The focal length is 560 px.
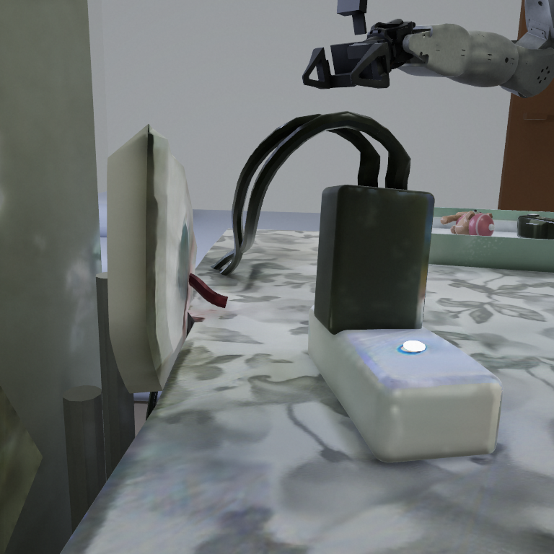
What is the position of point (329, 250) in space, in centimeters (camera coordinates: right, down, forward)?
(2.4, -1.2, 26.3)

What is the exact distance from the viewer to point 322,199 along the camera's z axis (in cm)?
28.1

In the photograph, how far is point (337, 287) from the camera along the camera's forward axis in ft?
0.83

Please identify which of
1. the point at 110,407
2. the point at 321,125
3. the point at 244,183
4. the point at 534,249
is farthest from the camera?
the point at 534,249

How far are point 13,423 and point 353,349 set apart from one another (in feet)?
0.57

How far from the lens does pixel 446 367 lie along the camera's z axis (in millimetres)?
214

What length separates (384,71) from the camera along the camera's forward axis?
89.1 cm

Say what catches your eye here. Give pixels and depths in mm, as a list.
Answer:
- toy figurine [480, 224]: 649 mm
- black cord [394, 179]: 256 mm

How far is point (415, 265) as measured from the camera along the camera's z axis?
0.26m

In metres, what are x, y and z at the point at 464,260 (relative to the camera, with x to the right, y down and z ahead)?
(0.183, -0.016, 0.549)

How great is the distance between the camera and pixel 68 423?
35.1cm

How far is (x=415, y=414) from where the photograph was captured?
201 millimetres

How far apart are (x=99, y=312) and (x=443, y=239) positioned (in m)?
0.33

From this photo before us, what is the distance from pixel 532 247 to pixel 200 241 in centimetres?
162.0

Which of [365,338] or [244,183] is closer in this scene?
[365,338]

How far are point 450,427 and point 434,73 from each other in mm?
975

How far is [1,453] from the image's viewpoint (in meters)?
0.27

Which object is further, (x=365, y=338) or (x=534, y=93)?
(x=534, y=93)
